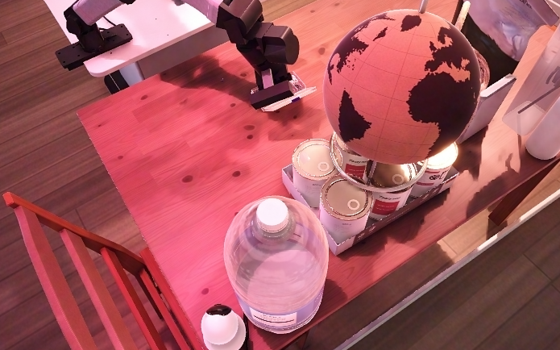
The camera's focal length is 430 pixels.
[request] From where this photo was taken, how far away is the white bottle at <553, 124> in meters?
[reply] 0.878 meters
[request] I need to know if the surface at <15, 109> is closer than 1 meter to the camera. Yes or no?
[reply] no
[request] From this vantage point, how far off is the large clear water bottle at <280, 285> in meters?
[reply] 0.560 meters
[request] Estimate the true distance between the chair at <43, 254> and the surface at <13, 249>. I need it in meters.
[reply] 1.184 meters
